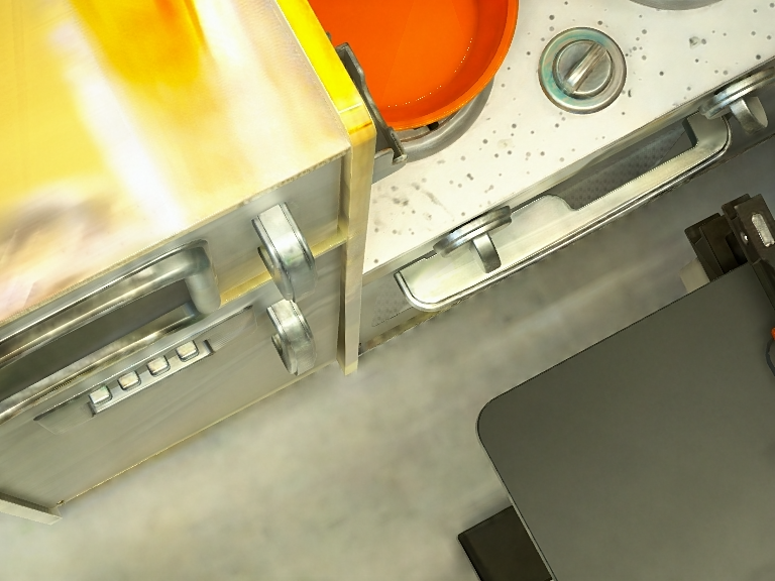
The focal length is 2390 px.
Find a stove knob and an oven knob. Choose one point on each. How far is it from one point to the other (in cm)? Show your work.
Stove knob: pixel (577, 64), depth ≈ 144.0 cm
Oven knob: pixel (754, 112), depth ≈ 150.1 cm
Offset across the image ≈ 11.8 cm
Depth offset = 150.1 - 144.0 = 6.1 cm
Straight-line distance = sqrt(offset across the image^2 + depth offset^2) = sqrt(11.8^2 + 6.1^2) = 13.3 cm
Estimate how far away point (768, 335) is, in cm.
128.4
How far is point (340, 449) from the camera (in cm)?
199.4
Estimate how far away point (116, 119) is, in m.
1.00
